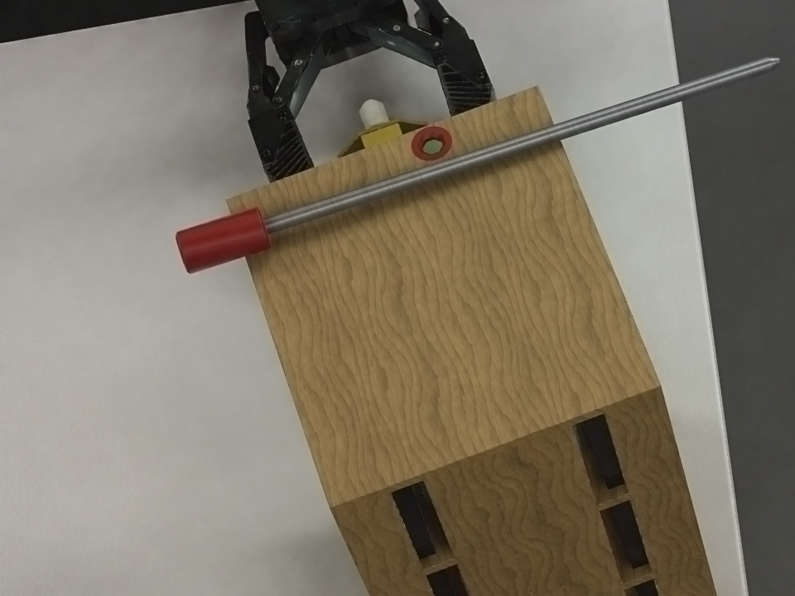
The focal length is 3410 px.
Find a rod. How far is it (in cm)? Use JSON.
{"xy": [238, 233], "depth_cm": 160.6}
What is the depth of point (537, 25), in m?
1.991
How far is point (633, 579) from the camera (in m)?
1.688
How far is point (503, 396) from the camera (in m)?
1.558
